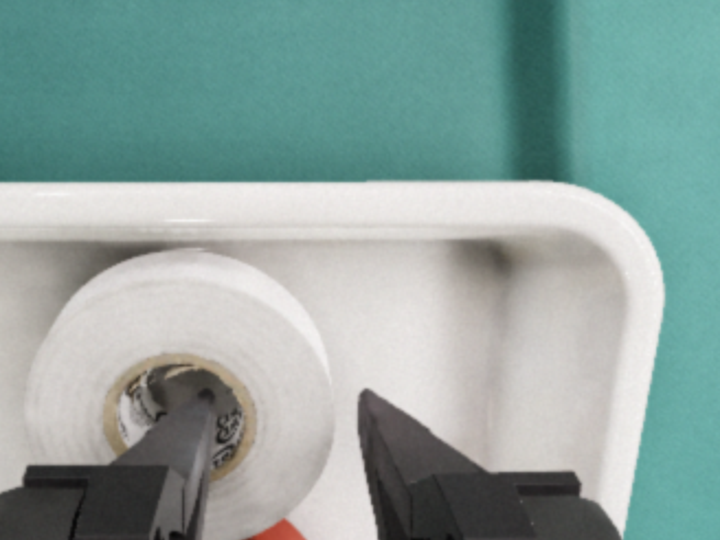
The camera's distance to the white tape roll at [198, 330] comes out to 7.3 in.
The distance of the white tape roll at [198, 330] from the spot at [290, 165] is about 2.2 in.
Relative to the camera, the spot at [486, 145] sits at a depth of 8.7 in.
